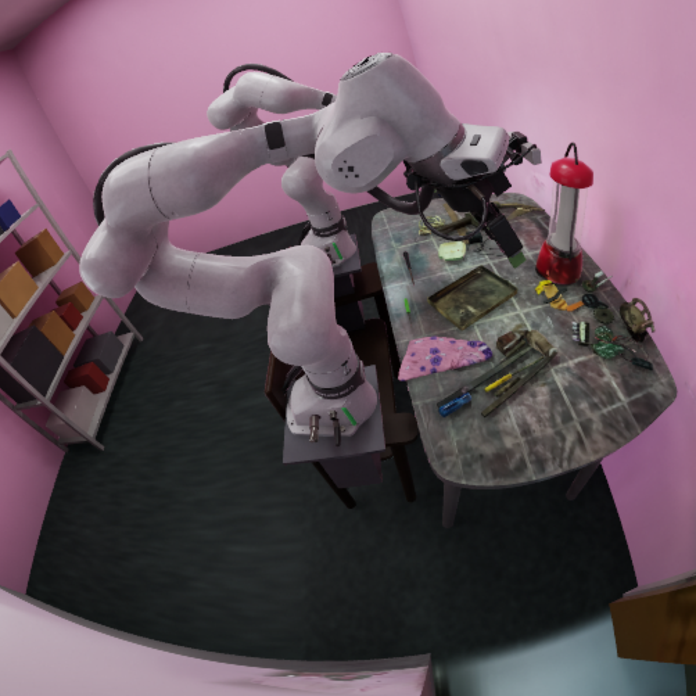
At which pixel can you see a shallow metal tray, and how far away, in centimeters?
[455,297], 103.8 centimeters

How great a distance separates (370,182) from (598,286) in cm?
84.9

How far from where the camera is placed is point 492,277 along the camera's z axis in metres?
1.051

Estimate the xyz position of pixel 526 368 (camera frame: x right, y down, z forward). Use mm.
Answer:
(425, 51, 810)

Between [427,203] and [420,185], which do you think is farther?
[427,203]

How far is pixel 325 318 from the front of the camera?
567 millimetres

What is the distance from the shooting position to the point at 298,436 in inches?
33.57

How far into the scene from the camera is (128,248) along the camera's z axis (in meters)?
0.454

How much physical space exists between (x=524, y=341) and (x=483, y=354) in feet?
0.389

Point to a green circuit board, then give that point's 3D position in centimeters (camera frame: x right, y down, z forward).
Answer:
(605,352), at (64.6, 2.1, 77.2)

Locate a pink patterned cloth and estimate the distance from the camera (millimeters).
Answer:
[452,357], 886 millimeters

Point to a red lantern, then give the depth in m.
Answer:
(562, 253), 0.896 m

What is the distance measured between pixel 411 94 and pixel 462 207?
0.167m

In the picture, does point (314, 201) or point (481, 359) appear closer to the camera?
point (481, 359)

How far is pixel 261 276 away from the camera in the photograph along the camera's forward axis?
60.7cm

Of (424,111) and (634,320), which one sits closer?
(424,111)

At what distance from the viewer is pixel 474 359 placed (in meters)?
0.868

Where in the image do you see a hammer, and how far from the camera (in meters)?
(548, 352), 0.802 meters

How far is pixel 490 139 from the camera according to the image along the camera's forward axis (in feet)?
1.167

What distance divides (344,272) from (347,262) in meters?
0.055

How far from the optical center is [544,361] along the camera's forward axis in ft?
2.631

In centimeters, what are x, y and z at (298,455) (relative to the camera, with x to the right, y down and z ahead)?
(-10.9, 24.7, 81.7)
